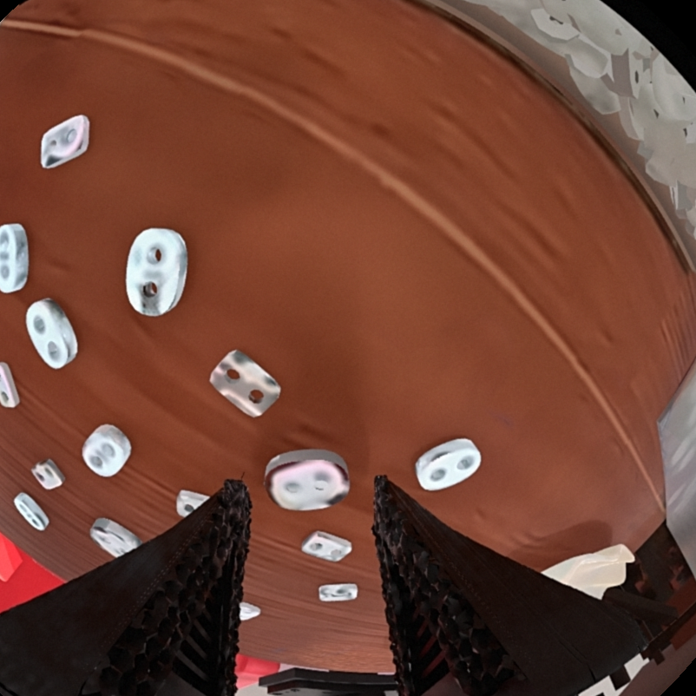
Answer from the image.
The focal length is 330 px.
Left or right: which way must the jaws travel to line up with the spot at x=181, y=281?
left
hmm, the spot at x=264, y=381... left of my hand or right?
left
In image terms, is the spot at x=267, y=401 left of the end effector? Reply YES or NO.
YES.
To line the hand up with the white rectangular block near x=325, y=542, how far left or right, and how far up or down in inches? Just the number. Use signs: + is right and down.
0.2, 1.3
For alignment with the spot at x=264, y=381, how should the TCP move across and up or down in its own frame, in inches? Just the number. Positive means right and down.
-0.4, -1.4
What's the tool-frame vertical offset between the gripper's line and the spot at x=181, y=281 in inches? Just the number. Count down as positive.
-2.5
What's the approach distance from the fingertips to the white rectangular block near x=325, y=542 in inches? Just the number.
0.3
